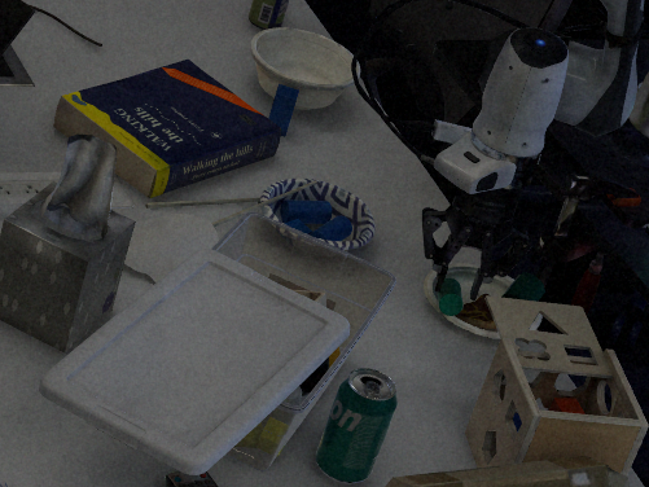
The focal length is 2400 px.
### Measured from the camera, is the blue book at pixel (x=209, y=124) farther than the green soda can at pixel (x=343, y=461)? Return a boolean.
true

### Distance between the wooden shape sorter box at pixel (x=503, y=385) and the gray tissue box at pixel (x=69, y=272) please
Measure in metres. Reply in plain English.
The direct distance between the wooden shape sorter box at pixel (x=503, y=385) and the gray tissue box at pixel (x=69, y=272) works out to 0.51 metres.

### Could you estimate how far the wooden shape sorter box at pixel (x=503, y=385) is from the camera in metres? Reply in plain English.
The estimated depth of the wooden shape sorter box at pixel (x=503, y=385) from the camera is 2.73 metres.

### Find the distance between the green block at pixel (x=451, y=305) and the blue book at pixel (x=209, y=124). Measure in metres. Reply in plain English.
Going straight from the green block at pixel (x=451, y=305) to the blue book at pixel (x=209, y=124) covers 0.42 metres.

